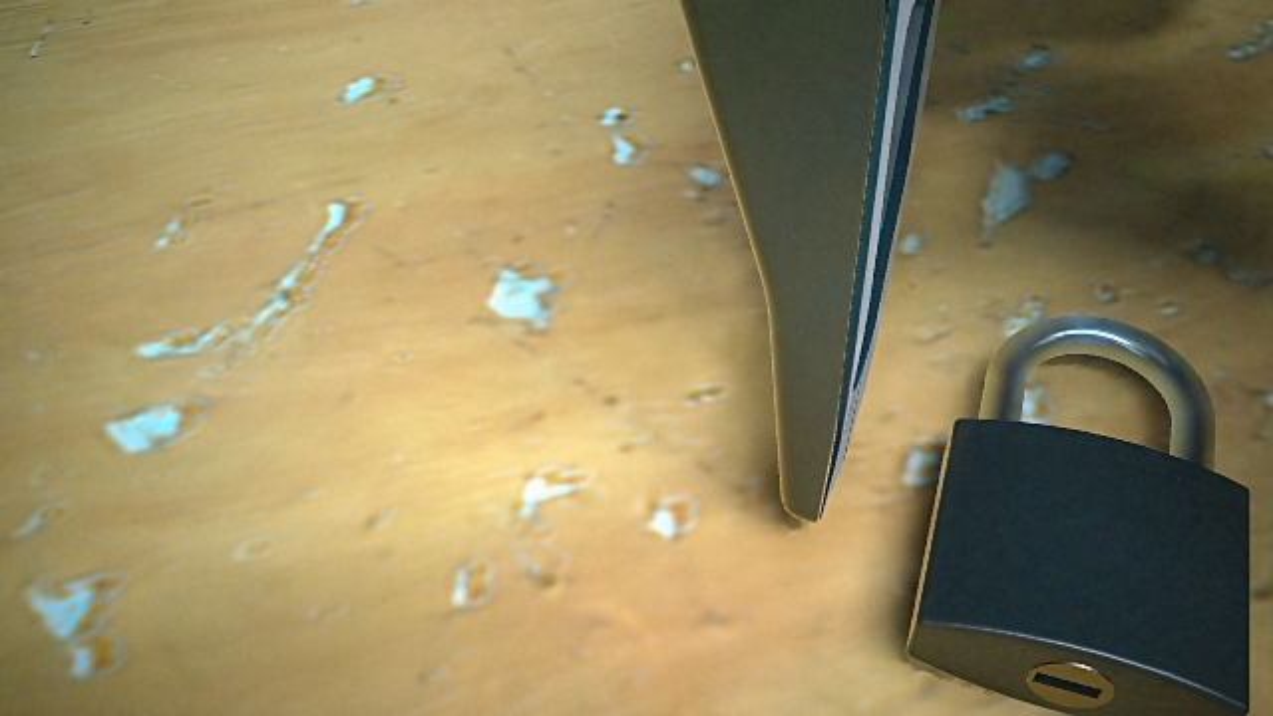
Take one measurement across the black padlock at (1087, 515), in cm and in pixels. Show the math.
Physical span ≈ 3.4 cm
Opposite edges: (933, 514), (1248, 517)
Span in pixels = sqrt((1248 - 933)^2 + (517 - 514)^2) = 315 px
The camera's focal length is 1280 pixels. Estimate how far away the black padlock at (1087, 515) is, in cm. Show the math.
Depth = focal length * physical span / span in pixels = 1280 * 3.4 / 315 = 13.8 cm
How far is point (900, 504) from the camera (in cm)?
15.2
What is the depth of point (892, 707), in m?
0.135
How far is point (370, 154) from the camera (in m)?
0.193
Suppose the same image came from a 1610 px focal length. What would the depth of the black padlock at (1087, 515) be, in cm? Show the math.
Depth = focal length * physical span / span in pixels = 1610 * 3.4 / 315 = 17.4 cm
